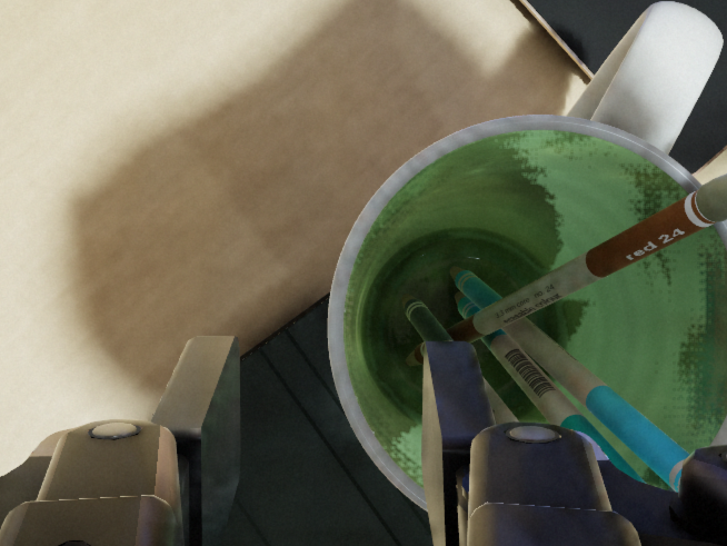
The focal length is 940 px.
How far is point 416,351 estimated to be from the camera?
11.92 inches

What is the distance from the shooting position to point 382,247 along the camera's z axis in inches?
10.87

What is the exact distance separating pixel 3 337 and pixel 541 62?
0.222 meters

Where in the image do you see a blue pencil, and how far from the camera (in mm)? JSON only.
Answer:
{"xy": [658, 456], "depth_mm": 179}

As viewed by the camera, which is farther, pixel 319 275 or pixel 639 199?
pixel 319 275

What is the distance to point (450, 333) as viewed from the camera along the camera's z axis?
0.278 m

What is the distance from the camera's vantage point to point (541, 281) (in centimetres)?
22.8

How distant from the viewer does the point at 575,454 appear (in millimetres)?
87

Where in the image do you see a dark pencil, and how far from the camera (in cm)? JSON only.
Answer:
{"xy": [415, 310], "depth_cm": 29.5}

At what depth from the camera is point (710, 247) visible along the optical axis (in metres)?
0.191

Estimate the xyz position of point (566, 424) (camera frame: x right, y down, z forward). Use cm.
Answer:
(4.4, 3.3, 20.6)

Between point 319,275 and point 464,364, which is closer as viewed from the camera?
point 464,364

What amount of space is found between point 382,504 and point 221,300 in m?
0.093

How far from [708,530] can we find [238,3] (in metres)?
0.304

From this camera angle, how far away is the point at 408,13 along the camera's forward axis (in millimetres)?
351

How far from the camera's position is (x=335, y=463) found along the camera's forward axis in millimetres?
328

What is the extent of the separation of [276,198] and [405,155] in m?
0.050

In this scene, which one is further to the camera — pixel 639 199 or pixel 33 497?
pixel 639 199

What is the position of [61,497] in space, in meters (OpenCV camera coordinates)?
(-0.025, 0.018, 0.077)
